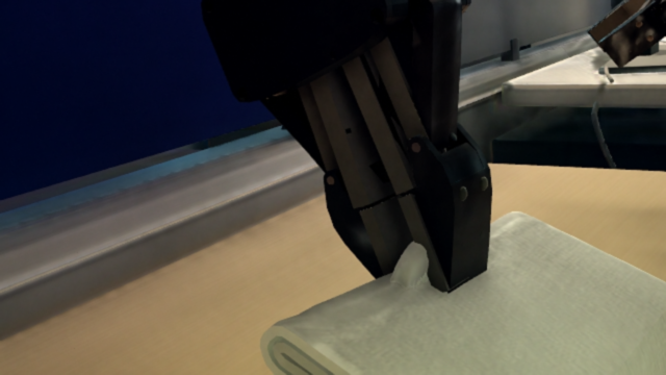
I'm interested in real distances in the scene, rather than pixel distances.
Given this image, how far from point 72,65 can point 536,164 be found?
780 millimetres

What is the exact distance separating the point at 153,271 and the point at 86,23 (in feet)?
0.71

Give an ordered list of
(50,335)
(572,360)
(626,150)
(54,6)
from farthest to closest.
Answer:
(626,150)
(54,6)
(50,335)
(572,360)

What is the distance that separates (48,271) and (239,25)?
390 mm

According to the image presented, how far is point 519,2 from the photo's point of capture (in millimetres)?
1424

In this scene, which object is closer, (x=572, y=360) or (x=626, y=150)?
(x=572, y=360)

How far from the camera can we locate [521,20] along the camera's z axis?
4.712 feet

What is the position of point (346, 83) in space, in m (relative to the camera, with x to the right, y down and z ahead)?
(0.005, -0.038, 0.303)

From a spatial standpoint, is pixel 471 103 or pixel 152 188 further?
pixel 471 103

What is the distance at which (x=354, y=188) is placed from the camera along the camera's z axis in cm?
30.0

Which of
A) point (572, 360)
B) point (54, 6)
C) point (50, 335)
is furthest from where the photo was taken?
point (54, 6)

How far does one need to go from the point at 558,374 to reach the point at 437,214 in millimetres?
65

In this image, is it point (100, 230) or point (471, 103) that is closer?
point (100, 230)

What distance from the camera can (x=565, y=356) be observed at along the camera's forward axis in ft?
0.88

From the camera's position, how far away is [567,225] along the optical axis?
28.80 inches

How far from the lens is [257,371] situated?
510mm

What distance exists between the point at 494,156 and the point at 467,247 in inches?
39.98

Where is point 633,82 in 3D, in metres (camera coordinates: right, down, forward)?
(0.400, -0.139, 1.096)

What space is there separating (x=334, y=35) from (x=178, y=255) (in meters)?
0.50

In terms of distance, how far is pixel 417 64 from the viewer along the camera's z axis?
10.84 inches

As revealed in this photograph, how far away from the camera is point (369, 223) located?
0.982 feet

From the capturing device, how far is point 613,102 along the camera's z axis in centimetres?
111.2

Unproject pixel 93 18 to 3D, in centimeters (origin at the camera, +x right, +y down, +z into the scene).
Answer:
(-19.8, -14.0, 68.1)
